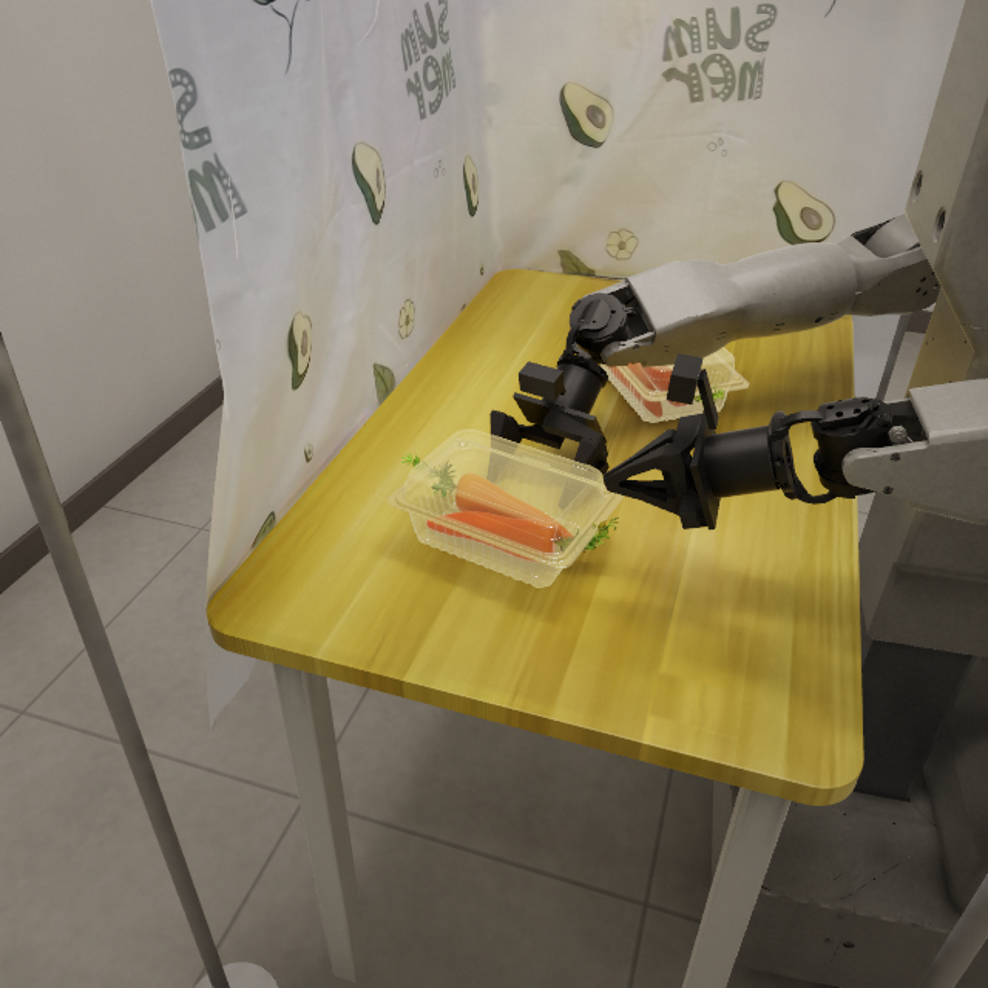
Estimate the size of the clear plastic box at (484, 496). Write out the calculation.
Physical span ≈ 19.6 cm
Opposite edges: (412, 468), (592, 538)
Apparent span = √((592 - 412)² + (538 - 468)²) = 193 px
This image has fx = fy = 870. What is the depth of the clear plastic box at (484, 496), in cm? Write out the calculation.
Distance from the camera = focal length × physical span / apparent span = 870 × 19.6 / 193 = 88.4 cm
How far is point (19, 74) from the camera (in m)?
1.727
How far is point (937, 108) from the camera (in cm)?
85.1
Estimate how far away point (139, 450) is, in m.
2.284
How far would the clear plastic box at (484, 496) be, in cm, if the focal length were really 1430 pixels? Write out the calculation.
Distance from the camera = focal length × physical span / apparent span = 1430 × 19.6 / 193 = 145.2 cm
